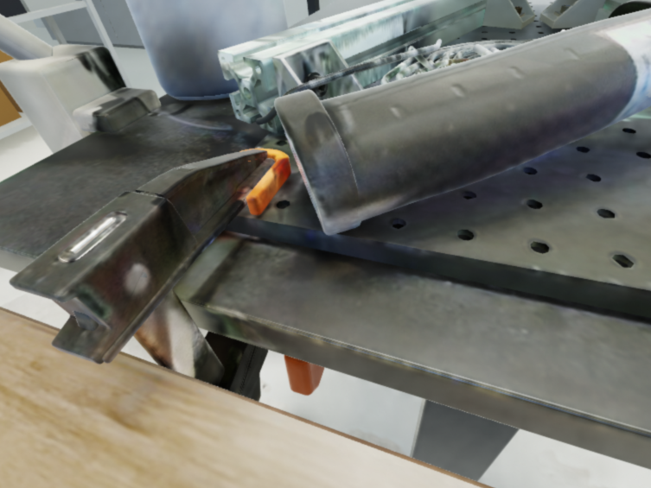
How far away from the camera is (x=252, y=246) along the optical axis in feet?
0.486

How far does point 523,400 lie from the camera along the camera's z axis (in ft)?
0.311

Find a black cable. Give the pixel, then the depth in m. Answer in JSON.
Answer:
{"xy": [317, 83], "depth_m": 0.167}

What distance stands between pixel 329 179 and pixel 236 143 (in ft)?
0.443

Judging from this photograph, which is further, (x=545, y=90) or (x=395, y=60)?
(x=395, y=60)

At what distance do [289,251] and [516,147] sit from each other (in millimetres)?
93

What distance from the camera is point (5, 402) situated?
0.119 metres

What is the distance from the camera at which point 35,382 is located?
4.82 inches

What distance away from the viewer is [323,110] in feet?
0.346

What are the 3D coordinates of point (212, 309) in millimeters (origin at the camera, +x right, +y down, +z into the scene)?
(-40, 23, 128)

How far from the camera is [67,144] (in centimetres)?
26.9

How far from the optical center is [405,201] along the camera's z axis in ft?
0.386

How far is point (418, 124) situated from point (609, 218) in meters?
0.085

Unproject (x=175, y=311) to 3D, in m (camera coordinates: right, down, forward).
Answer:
(-0.051, 0.023, 0.124)

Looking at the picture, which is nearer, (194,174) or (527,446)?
(194,174)

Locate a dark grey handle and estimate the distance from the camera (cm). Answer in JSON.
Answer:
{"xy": [389, 161], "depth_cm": 10.4}

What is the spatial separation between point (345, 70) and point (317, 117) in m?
0.085

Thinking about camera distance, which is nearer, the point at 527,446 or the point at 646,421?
the point at 646,421

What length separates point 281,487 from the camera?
93 mm
